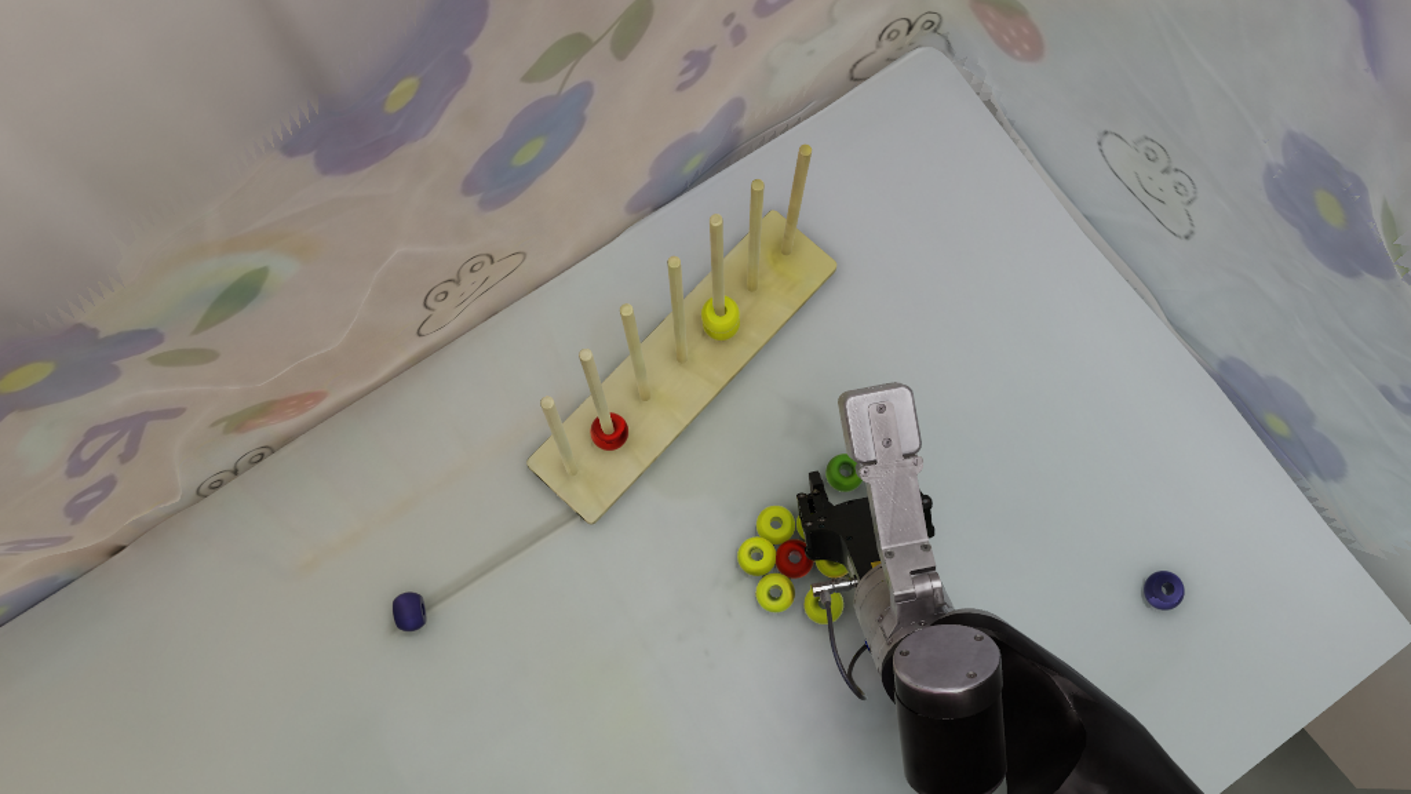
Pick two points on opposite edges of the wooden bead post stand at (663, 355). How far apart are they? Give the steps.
Real size: about 27.1 cm
Edges: (543, 482), (799, 214)
Size in the image = sqrt((799 - 543)^2 + (482 - 214)^2) = 371 px
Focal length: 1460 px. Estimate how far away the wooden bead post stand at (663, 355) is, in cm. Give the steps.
Depth = focal length * real size / size in the image = 1460 * 27.1 / 371 = 106.6 cm
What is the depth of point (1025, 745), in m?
0.835
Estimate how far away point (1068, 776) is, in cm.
78.5
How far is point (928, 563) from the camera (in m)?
0.840
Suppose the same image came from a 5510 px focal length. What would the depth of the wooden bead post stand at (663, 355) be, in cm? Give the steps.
Depth = focal length * real size / size in the image = 5510 * 27.1 / 371 = 402.5 cm
